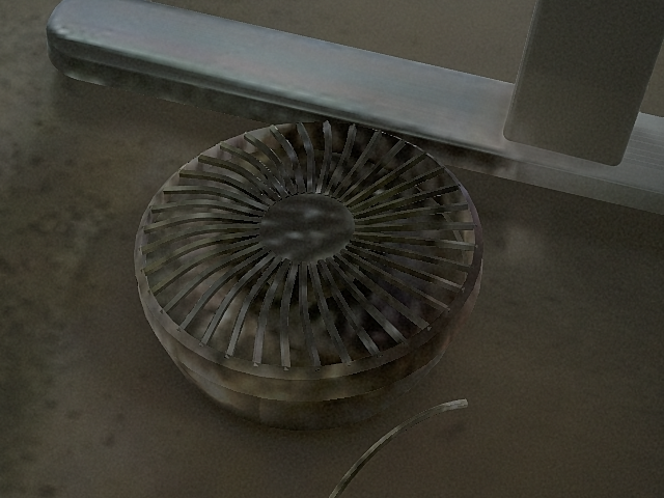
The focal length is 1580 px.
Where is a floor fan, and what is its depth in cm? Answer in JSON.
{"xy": [237, 281], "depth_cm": 94.2}
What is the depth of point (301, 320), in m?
0.887
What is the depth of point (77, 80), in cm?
111.8
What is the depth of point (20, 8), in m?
1.160
